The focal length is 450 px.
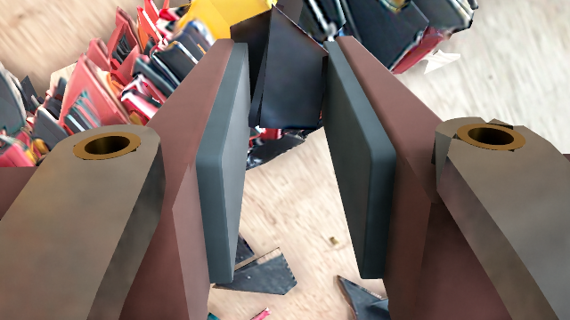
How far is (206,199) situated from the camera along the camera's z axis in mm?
54

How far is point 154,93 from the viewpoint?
0.183 meters

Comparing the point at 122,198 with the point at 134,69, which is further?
the point at 134,69

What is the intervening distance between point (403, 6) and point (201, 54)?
80mm

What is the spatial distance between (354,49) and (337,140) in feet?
0.075

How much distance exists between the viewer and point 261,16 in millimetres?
101

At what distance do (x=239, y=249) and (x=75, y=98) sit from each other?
12.9cm

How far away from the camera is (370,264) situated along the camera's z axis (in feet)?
0.196

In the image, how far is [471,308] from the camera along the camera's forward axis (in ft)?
0.150

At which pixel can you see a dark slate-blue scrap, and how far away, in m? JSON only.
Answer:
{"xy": [262, 269], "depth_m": 0.277}

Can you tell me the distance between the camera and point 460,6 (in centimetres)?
17.2

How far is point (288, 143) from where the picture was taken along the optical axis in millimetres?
229

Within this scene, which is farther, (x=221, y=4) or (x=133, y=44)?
(x=133, y=44)

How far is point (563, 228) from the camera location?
2.9 centimetres

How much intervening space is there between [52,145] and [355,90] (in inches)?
6.76

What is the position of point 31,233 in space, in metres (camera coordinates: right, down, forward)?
(-0.017, 0.005, 0.030)

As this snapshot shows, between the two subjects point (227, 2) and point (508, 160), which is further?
point (227, 2)

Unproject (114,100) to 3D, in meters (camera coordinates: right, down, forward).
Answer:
(-0.070, -0.025, 0.185)
